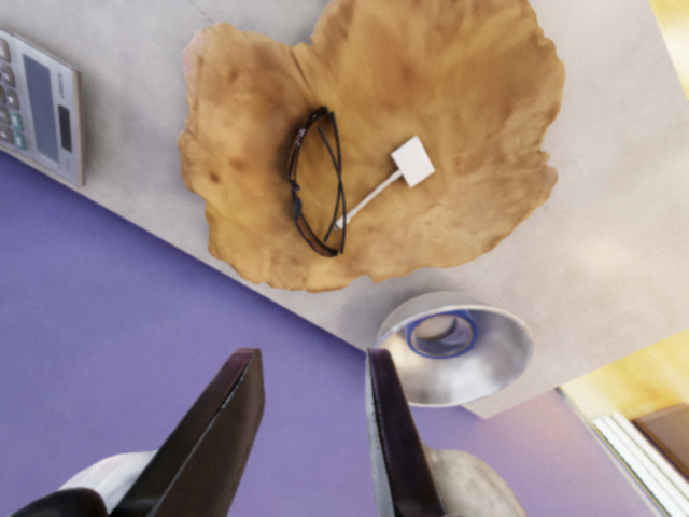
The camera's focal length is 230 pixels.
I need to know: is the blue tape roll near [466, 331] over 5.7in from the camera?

Yes

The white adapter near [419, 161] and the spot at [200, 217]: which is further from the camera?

spot at [200, 217]

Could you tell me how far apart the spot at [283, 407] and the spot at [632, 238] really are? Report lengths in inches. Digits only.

18.1

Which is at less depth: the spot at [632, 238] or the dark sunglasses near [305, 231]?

dark sunglasses near [305, 231]

